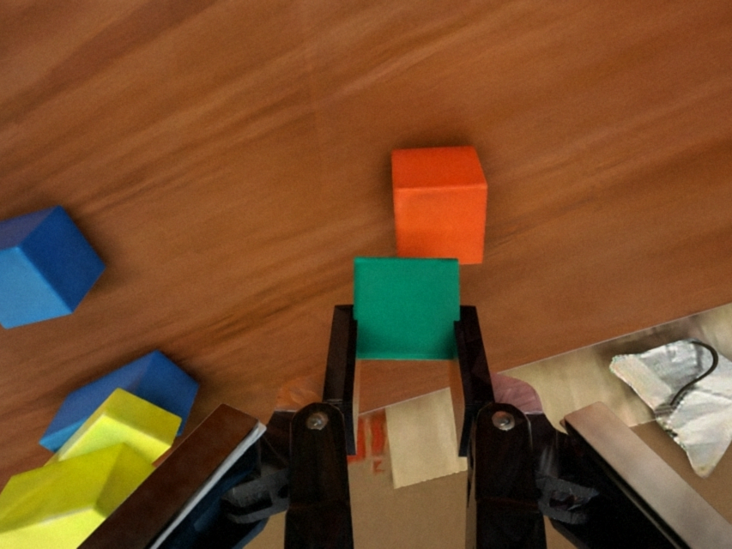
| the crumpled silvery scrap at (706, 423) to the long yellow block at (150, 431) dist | 231 millimetres |
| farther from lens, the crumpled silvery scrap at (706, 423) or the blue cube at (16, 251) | the crumpled silvery scrap |
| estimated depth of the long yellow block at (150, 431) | 214 millimetres |
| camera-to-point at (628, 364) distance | 238 millimetres |
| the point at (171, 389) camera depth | 241 millimetres |
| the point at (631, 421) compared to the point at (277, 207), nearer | the point at (277, 207) |
